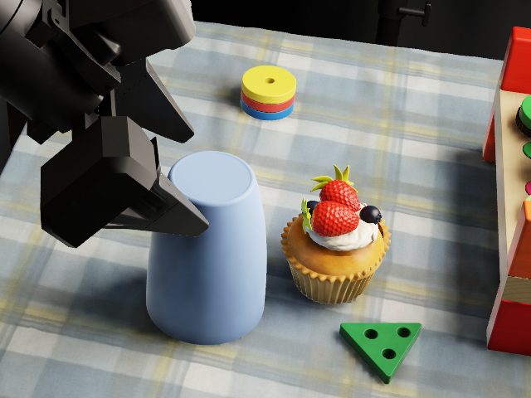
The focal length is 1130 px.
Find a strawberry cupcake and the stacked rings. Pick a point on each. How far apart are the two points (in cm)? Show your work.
Strawberry cupcake: at (338, 246), depth ~ 70.5 cm
Stacked rings: at (280, 80), depth ~ 89.0 cm
Gap across the image ~ 12.8 cm
Depth gap = 89.0 - 70.5 = 18.5 cm
Total distance = sqrt(gap across the image**2 + depth gap**2) = sqrt(12.8**2 + 18.5**2) = 22.5 cm
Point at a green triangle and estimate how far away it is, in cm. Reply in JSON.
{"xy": [368, 348], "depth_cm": 70.0}
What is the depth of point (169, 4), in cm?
56.1
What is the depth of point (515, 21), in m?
1.287
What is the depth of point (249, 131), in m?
0.876
